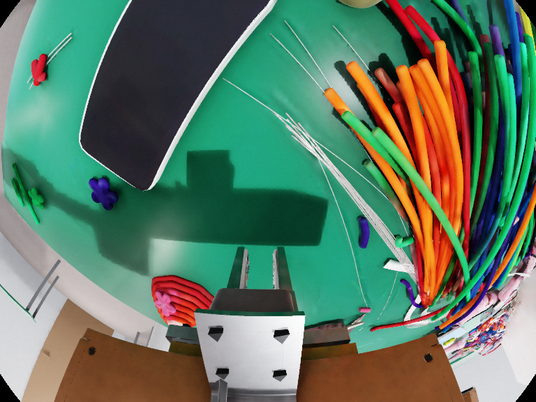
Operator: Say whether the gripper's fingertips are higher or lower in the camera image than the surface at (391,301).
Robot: Higher.
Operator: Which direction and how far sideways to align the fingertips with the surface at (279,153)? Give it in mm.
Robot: Right 12 mm.
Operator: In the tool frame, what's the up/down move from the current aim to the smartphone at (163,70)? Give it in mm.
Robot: Up 118 mm.
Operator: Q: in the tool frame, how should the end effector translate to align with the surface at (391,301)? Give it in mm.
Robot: Right 162 mm, then down 122 mm.
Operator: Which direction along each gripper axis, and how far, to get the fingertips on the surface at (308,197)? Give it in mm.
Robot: Right 33 mm, then up 32 mm, then forward 25 mm.
